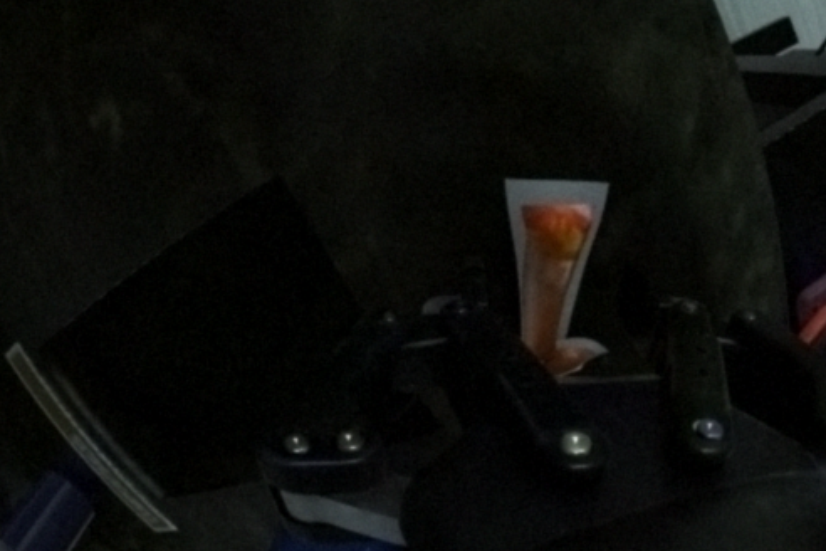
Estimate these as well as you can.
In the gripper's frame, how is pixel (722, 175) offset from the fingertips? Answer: 70 mm right, 42 mm up and 7 mm forward
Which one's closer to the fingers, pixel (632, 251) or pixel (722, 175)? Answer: pixel (632, 251)
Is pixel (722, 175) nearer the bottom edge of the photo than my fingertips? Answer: no
